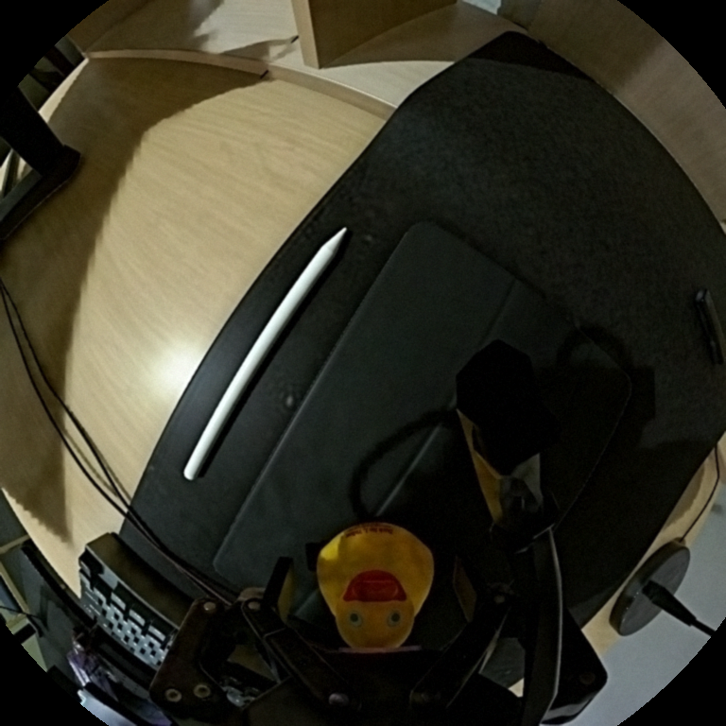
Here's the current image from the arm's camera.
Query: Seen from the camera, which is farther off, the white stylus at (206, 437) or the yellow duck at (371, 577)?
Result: The white stylus.
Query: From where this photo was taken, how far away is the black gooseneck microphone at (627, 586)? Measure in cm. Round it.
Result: 16 cm.
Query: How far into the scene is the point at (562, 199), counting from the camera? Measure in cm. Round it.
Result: 14 cm.
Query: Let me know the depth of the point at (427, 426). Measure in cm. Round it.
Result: 15 cm.
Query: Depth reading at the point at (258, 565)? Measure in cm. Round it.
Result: 15 cm.
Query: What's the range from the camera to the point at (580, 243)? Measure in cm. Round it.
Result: 15 cm.
